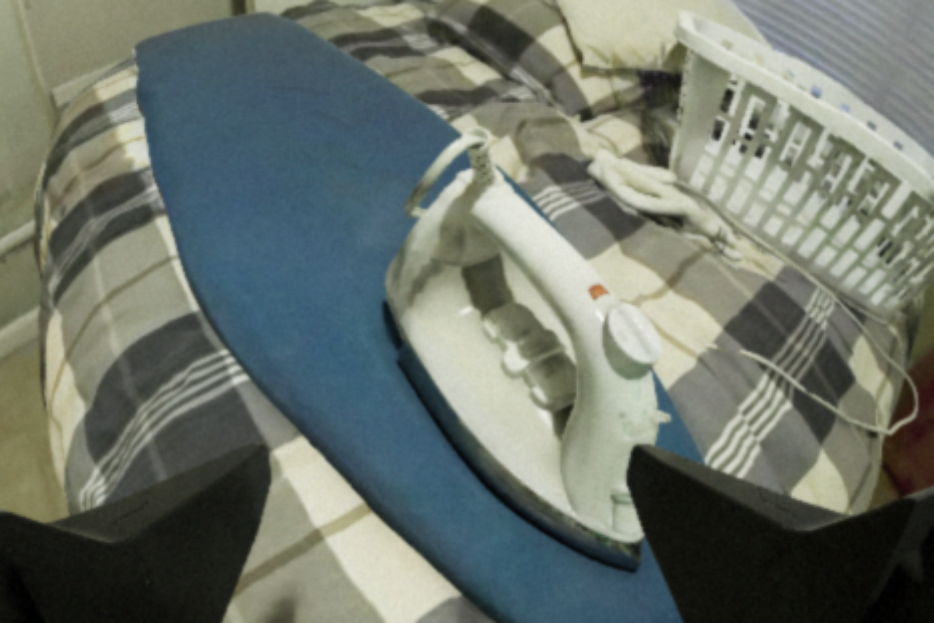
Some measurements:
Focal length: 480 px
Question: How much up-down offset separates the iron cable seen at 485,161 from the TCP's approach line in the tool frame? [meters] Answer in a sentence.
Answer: In tool coordinates, the vertical delta from the gripper's pointing axis to the iron cable seen at 485,161 is 0.085m up.

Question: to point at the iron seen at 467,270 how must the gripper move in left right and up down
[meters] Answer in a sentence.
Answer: Aligning the claw with the iron seen at 467,270 in the end effector's frame takes 0.023m right and 0.022m up.

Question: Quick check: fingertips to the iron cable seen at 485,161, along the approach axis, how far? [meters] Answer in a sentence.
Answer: Along where the gripper points, the separation between its tips and the iron cable seen at 485,161 is 0.154m.

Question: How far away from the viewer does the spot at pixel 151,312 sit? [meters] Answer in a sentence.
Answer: In this image, the depth of the spot at pixel 151,312 is roughly 0.373m.

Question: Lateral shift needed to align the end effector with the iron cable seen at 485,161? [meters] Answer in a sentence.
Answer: Relative to the jaws, the side-to-side position of the iron cable seen at 485,161 is 0.026m right.

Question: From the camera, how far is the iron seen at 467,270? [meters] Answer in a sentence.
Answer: From the lens, the iron seen at 467,270 is about 0.299m away.

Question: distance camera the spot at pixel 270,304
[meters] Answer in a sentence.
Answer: Relative to the camera, the spot at pixel 270,304 sits at a depth of 0.354m.

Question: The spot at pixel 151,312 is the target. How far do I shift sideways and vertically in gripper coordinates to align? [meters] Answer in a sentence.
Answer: To center the spot at pixel 151,312 on the tool axis, the gripper moves 0.237m left and 0.016m down.

